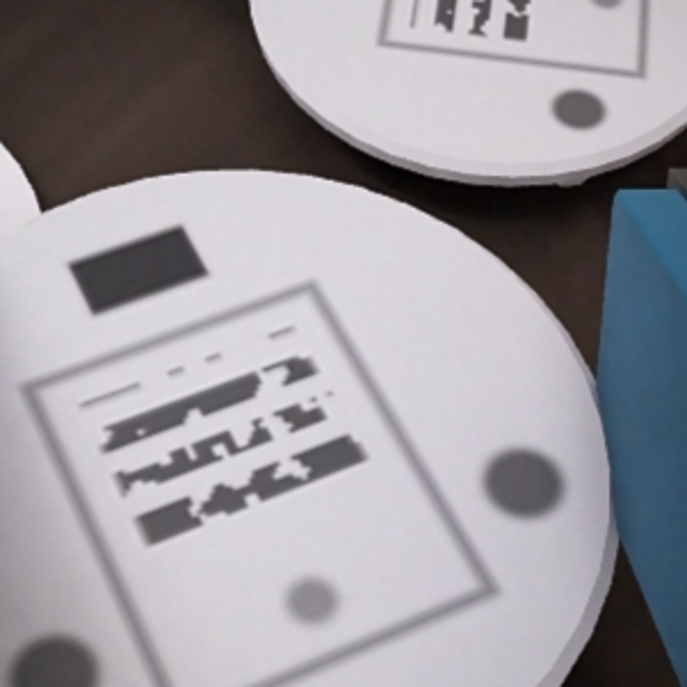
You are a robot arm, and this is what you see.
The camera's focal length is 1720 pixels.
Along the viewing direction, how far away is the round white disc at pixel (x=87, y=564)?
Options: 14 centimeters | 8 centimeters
8 centimeters

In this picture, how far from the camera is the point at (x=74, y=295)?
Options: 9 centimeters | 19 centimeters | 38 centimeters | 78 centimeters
9 centimeters

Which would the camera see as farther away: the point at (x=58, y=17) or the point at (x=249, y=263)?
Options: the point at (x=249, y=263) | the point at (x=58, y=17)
the point at (x=58, y=17)

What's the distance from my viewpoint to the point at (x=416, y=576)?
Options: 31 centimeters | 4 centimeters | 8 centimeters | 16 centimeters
8 centimeters

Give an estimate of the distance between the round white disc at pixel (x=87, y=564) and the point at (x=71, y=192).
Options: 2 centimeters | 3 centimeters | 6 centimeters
6 centimeters

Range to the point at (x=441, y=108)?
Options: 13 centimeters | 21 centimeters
13 centimeters

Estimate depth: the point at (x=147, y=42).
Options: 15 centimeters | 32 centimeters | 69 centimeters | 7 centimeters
15 centimeters

